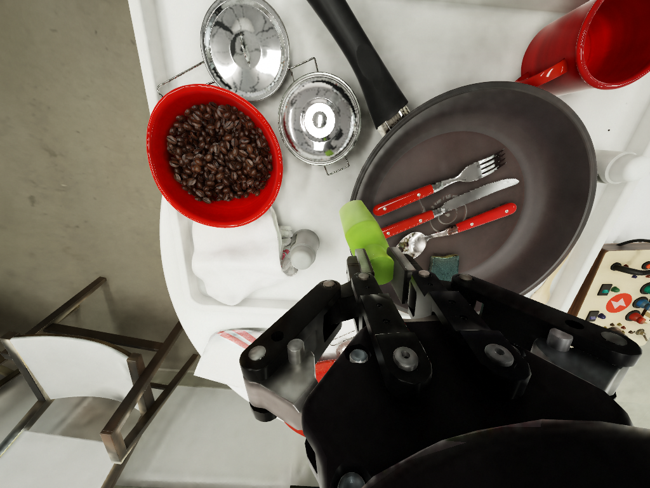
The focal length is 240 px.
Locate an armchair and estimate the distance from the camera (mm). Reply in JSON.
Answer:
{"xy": [80, 363], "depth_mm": 962}

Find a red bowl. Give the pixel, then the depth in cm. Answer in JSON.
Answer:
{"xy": [169, 108], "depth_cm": 26.8}

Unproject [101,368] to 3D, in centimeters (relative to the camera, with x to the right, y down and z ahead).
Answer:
(-92.1, 51.1, 97.1)

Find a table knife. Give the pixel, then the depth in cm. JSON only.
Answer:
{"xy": [461, 199], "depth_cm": 34.5}

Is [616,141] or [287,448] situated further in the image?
[287,448]

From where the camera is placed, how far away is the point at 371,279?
119 mm

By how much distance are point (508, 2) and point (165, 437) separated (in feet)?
5.99

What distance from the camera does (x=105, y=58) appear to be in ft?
2.92

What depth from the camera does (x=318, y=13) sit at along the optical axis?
0.708ft

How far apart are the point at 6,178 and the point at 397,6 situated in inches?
67.04

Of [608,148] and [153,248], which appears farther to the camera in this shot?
[153,248]

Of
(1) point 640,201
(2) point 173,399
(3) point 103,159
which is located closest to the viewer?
(1) point 640,201

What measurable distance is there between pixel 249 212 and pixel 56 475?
143.7 centimetres

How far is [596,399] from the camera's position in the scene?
6.2 centimetres

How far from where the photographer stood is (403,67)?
29.2 centimetres

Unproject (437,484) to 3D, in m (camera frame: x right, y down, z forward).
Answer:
(0.015, 0.032, 0.032)

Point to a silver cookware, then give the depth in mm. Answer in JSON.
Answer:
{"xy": [325, 131], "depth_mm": 274}

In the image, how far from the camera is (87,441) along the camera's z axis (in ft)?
3.24

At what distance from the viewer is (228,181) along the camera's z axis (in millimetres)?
323

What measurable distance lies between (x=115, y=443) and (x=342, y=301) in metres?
1.19

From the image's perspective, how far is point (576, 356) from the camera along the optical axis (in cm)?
7.9
